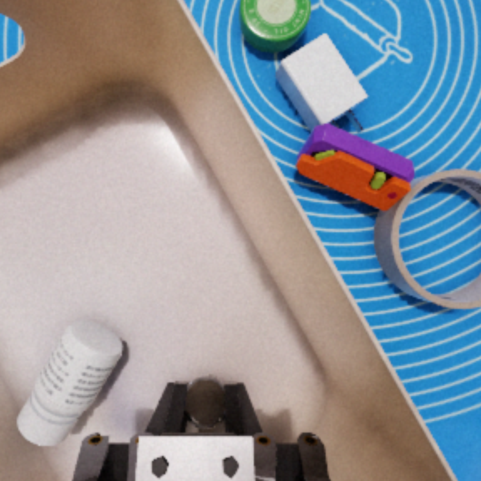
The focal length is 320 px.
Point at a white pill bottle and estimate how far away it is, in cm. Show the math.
Location: (97, 348)
Edges: (50, 357), (101, 388)
Apparent size = sqrt((101 - 50)^2 + (388 - 357)^2) = 60 px
Physical size ≈ 3.4 cm
Depth = focal length * physical size / apparent size = 320 * 3.4 / 60 = 18.1 cm
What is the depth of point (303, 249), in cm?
11.4
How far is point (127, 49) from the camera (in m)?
0.172
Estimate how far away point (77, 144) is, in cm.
21.3
